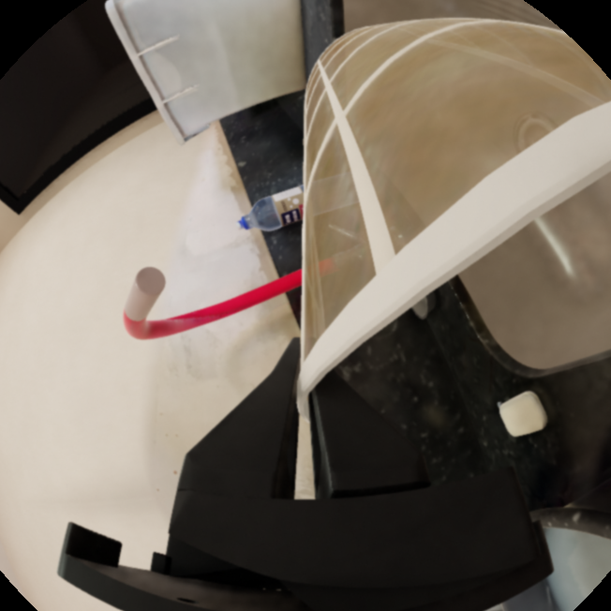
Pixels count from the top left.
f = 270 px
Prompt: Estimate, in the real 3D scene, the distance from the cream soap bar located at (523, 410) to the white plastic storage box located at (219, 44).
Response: As the crow flies, the cream soap bar located at (523, 410) to the white plastic storage box located at (219, 44) is 65 cm.

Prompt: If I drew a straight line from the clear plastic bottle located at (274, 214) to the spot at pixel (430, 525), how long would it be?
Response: The actual distance between the clear plastic bottle located at (274, 214) and the spot at pixel (430, 525) is close to 43 cm.

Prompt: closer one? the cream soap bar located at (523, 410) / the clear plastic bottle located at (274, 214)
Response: Out of the cream soap bar located at (523, 410) and the clear plastic bottle located at (274, 214), closest to the camera is the cream soap bar.

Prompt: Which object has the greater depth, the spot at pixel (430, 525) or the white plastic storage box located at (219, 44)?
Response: Measured from the camera, the farther of the spot at pixel (430, 525) and the white plastic storage box located at (219, 44) is the white plastic storage box located at (219, 44).

